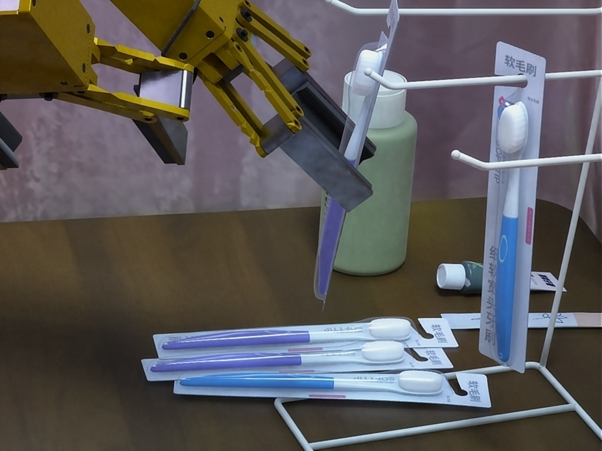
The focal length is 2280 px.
The photo places point (241, 32) at a depth of 1.43 m.
The Euclidean distance from the white wire rack @ (586, 418) to the blue toothbrush packet @ (507, 193) measures 0.23 m.
Of point (548, 315) and point (223, 24), the camera is closer to point (223, 24).
The depth at the blue toothbrush packet @ (507, 193) is 1.46 m.
Going straight from the purple toothbrush packet @ (352, 137) to point (27, 256) covers 0.43 m.
